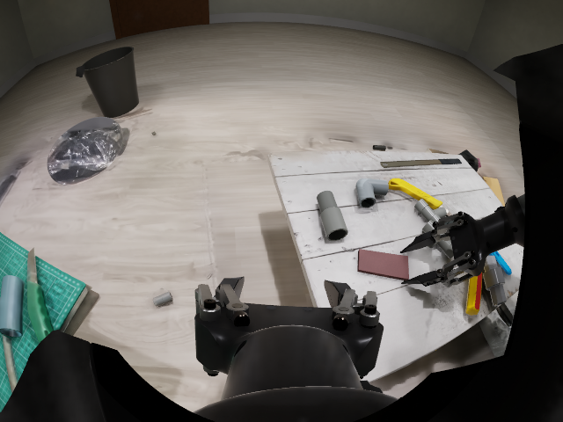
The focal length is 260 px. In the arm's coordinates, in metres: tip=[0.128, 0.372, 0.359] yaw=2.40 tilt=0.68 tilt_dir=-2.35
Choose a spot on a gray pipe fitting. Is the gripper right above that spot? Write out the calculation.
Gray pipe fitting: at (326, 200)
Going straight down, the gripper lands at: (271, 340)
Offset right in the picture ≈ 0.068 m
Offset up in the picture ≈ 0.173 m
Picture right, in the arm's axes = (cos(yaw), sin(yaw)) = (cos(2.40), sin(2.40)) = (-0.737, 0.675)
Picture up, in the arm's axes = (-sin(yaw), cos(yaw)) = (-0.675, -0.737)
Move = offset right · picture right + offset up · picture up = 0.068 · (-0.737, 0.675) + 0.173 · (-0.675, -0.737) = (-0.167, -0.082) m
Goal = tip + move = (0.128, 0.372) + (-0.167, -0.082) = (-0.039, 0.290) m
Length of the move = √((-0.167)² + (-0.082)²) = 0.186 m
Lined up (within 0.02 m)? 0.186 ≥ 0.02, so no
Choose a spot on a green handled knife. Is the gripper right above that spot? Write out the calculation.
Green handled knife: at (40, 314)
Going straight down, the gripper lands at: (271, 340)
Offset right in the picture ≈ -0.342 m
Offset up in the picture ≈ -0.073 m, ignoring height (the point only appears above the landing spot because of the viewpoint)
Picture right, in the arm's axes = (cos(yaw), sin(yaw)) = (cos(2.40), sin(2.40)) = (-0.737, 0.675)
Picture up, in the arm's axes = (-sin(yaw), cos(yaw)) = (-0.675, -0.737)
Move = offset right · picture right + offset up · picture up = -0.342 · (-0.737, 0.675) + (-0.073) · (-0.675, -0.737) = (0.301, -0.177) m
Goal = tip + move = (0.128, 0.372) + (0.301, -0.177) = (0.429, 0.195) m
Length of the move = √(0.301² + (-0.177)²) = 0.349 m
Lined up (within 0.02 m)? 0.349 ≥ 0.02, so no
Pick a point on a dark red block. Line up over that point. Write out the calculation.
Dark red block: at (395, 265)
Going straight down, the gripper lands at: (271, 340)
Offset right in the picture ≈ 0.177 m
Offset up in the picture ≈ 0.075 m
Picture right, in the arm's axes = (cos(yaw), sin(yaw)) = (cos(2.40), sin(2.40)) = (-0.737, 0.675)
Picture up, in the arm's axes = (-sin(yaw), cos(yaw)) = (-0.675, -0.737)
Move = offset right · picture right + offset up · picture up = 0.177 · (-0.737, 0.675) + 0.075 · (-0.675, -0.737) = (-0.181, 0.064) m
Goal = tip + move = (0.128, 0.372) + (-0.181, 0.064) = (-0.053, 0.436) m
Length of the move = √((-0.181)² + 0.064²) = 0.192 m
Lined up before the move (within 0.02 m)? 0.192 ≥ 0.02, so no
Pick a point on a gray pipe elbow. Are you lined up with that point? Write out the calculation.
Gray pipe elbow: at (365, 197)
Going straight down, the gripper lands at: (271, 340)
Offset right in the picture ≈ 0.138 m
Offset up in the picture ≈ 0.190 m
Picture right, in the arm's axes = (cos(yaw), sin(yaw)) = (cos(2.40), sin(2.40)) = (-0.737, 0.675)
Picture up, in the arm's axes = (-sin(yaw), cos(yaw)) = (-0.675, -0.737)
Move = offset right · picture right + offset up · picture up = 0.138 · (-0.737, 0.675) + 0.190 · (-0.675, -0.737) = (-0.230, -0.047) m
Goal = tip + move = (0.128, 0.372) + (-0.230, -0.047) = (-0.102, 0.325) m
Length of the move = √((-0.230)² + (-0.047)²) = 0.235 m
Lined up (within 0.02 m)? 0.235 ≥ 0.02, so no
